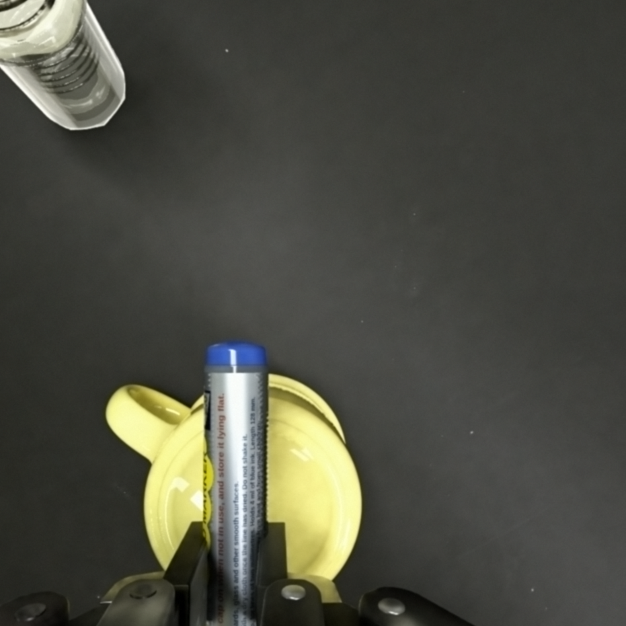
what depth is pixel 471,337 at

26.5 cm

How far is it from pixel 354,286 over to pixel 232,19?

16.8 cm

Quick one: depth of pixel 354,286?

26.2 cm

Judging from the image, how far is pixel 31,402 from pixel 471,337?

25.2 cm

